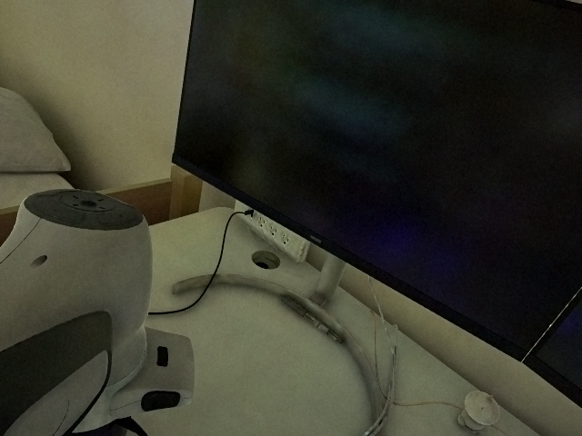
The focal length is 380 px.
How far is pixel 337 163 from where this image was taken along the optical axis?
1.692 feet

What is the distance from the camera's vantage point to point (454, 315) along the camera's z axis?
49.0cm

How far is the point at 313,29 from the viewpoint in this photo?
0.482m

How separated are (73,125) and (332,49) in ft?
4.847

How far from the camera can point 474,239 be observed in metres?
0.451

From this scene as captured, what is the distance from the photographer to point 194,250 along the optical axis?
2.621 feet

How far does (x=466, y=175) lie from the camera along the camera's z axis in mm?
437

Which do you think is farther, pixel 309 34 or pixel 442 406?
pixel 442 406

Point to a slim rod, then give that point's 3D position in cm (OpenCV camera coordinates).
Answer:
(305, 313), at (2.6, 17.7, 70.4)

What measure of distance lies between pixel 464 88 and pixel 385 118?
92 mm

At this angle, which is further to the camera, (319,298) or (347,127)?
(319,298)

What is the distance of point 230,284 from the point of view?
736 mm

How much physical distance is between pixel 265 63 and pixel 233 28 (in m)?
0.072

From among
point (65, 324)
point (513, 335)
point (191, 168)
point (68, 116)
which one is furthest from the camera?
point (68, 116)

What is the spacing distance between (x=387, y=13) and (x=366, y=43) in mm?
38

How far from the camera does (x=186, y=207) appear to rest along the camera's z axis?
3.158ft

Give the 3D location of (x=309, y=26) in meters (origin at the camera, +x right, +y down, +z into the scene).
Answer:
(0.024, -0.243, 0.483)

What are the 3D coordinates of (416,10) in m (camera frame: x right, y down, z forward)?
(0.138, -0.227, 0.416)
